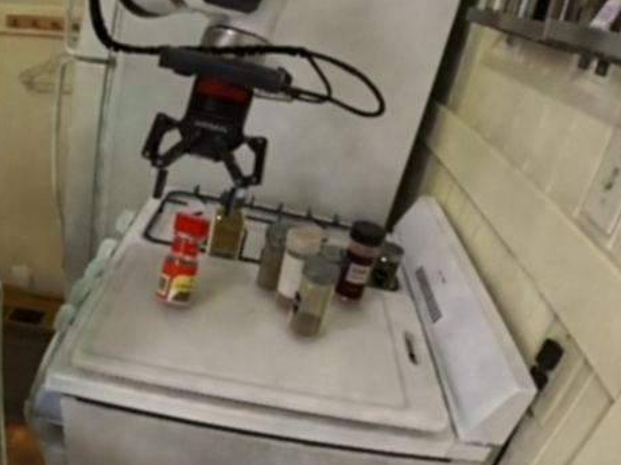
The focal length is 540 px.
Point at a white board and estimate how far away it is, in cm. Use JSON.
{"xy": [260, 359], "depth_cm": 62.2}
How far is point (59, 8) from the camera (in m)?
1.509
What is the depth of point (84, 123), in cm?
101.5
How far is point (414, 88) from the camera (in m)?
1.029
